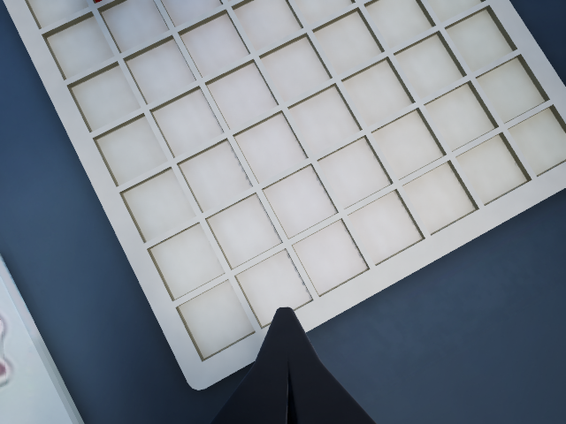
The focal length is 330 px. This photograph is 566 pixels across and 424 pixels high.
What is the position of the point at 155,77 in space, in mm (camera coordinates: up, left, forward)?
(65, 61, 159)

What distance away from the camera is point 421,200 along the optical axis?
154 mm

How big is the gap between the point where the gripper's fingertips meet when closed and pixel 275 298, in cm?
3.9

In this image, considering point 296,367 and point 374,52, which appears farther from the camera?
point 374,52

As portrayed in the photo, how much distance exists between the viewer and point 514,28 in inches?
6.35

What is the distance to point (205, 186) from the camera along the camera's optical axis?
0.504 ft

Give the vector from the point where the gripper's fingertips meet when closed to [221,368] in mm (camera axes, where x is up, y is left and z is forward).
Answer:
(-31, 27, 32)

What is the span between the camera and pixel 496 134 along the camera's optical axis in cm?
15.5

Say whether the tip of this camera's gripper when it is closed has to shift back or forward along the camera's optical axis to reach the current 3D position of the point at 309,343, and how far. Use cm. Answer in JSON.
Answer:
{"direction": "back", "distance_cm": 2.8}

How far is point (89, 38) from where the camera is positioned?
0.16m

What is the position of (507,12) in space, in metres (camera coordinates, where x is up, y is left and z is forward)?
(0.098, -0.110, 0.162)

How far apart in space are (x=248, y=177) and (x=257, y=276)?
0.149 ft

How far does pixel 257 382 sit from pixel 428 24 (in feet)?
0.58

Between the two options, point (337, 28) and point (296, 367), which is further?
point (337, 28)

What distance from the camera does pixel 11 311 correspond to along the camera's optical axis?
14.3cm

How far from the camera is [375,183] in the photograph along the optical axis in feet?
0.51

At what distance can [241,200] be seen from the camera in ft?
0.50

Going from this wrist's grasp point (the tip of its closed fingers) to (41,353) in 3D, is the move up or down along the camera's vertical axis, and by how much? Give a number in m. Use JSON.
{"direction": "down", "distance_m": 0.025}

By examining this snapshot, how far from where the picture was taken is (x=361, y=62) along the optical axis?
16.1cm

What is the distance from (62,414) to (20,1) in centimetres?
19.1

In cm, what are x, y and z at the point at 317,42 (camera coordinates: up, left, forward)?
(8.1, -1.7, 15.9)

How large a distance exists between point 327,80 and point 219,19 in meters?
0.06

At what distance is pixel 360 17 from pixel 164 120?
0.11 metres

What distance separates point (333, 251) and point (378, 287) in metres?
0.03
